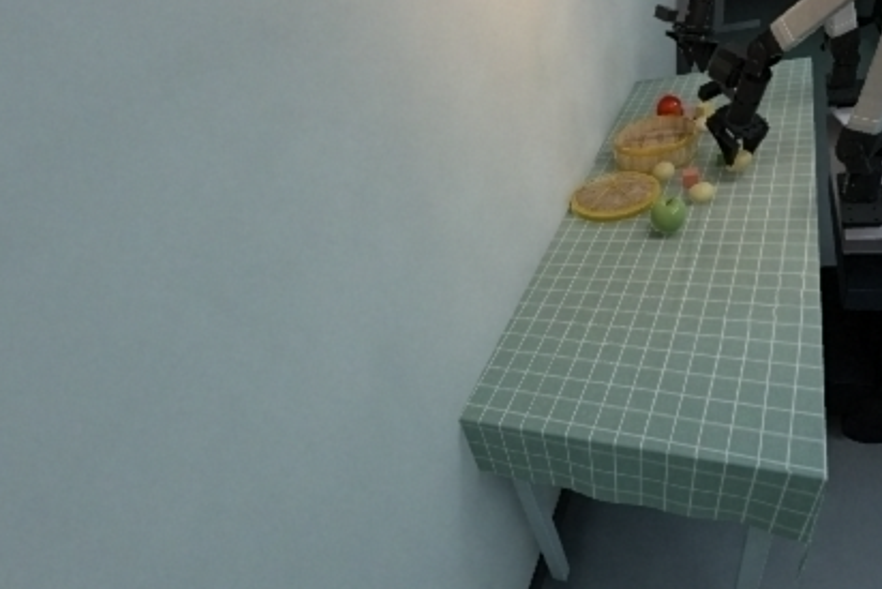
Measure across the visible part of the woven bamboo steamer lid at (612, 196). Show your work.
Real span ≈ 21.2 cm
Edge pixels: (571, 204), (658, 189)
Apparent span = √((658 - 571)² + (204 - 189)²) = 88 px
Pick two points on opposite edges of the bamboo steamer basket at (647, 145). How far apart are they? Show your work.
Real span ≈ 23.4 cm
Edge pixels: (612, 145), (697, 145)
Apparent span = 697 - 612 = 85 px
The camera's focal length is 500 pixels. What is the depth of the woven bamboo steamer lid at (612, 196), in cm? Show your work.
Depth = focal length × real span / apparent span = 500 × 21.2 / 88 = 120.5 cm
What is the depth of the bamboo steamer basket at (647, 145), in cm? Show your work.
Depth = focal length × real span / apparent span = 500 × 23.4 / 85 = 137.6 cm
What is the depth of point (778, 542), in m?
1.320
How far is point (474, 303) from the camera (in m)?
0.891
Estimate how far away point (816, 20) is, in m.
0.873
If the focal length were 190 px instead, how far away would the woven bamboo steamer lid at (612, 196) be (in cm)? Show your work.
Depth = focal length × real span / apparent span = 190 × 21.2 / 88 = 45.8 cm
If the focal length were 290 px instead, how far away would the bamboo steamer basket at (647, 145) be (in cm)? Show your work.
Depth = focal length × real span / apparent span = 290 × 23.4 / 85 = 79.8 cm
